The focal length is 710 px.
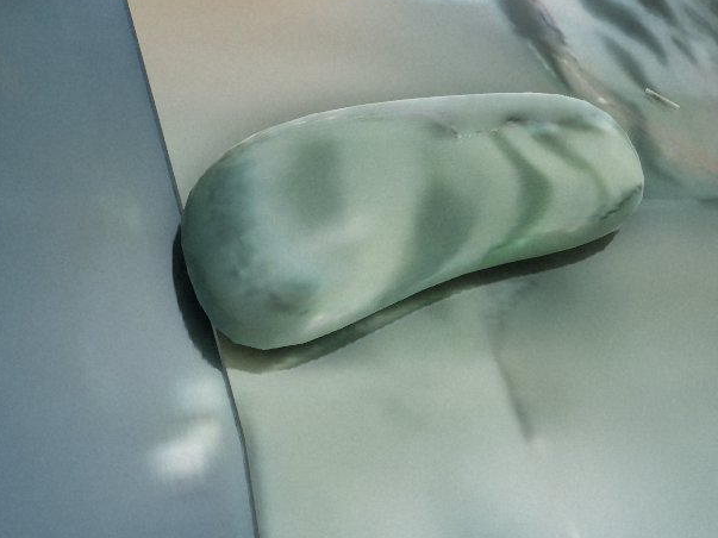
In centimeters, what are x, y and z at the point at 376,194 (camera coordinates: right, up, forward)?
(0.3, 1.4, 13.3)

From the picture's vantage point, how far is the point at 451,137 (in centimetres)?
14.8

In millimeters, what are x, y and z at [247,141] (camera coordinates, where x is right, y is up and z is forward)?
(-22, 25, 139)

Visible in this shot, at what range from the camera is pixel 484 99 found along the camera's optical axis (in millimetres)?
164

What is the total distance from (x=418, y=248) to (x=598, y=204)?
0.051m

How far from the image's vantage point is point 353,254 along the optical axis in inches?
4.95

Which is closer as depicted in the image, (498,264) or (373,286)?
(373,286)

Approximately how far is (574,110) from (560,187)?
0.033 m

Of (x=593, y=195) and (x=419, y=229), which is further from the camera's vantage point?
(x=593, y=195)

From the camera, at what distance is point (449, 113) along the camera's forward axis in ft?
0.504

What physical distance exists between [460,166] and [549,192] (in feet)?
0.073

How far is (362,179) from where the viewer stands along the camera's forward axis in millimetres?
134

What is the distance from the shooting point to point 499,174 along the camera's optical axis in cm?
14.8

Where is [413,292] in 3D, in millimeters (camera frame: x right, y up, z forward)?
(11, -5, 144)

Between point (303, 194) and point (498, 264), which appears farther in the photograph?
point (498, 264)

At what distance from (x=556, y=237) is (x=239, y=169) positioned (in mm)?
72

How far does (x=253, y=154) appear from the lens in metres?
0.135

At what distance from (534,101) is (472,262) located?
0.048 m

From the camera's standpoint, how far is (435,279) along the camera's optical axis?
14.5cm

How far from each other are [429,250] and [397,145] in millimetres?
22

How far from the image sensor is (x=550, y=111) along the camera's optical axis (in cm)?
17.0
